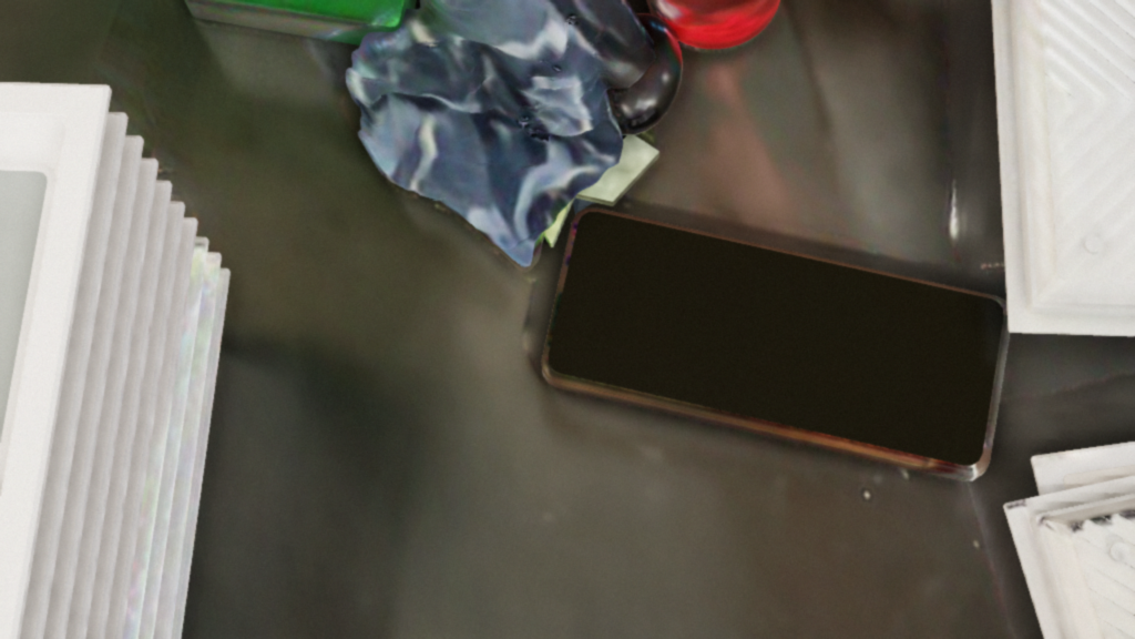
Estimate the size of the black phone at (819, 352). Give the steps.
True size ~ 20.0 cm
Edge pixels: (555, 294), (1000, 393)
Size in the image = sqrt((1000 - 555)**2 + (393 - 294)**2) = 456 px
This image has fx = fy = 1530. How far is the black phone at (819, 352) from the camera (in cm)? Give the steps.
Distance = focal length * true size / size in the image = 1530 * 20.0 / 456 = 67.1 cm
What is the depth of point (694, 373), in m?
0.673
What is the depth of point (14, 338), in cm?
51.3
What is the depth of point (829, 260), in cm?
68.8
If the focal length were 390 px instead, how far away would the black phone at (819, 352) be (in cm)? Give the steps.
Distance = focal length * true size / size in the image = 390 * 20.0 / 456 = 17.1 cm
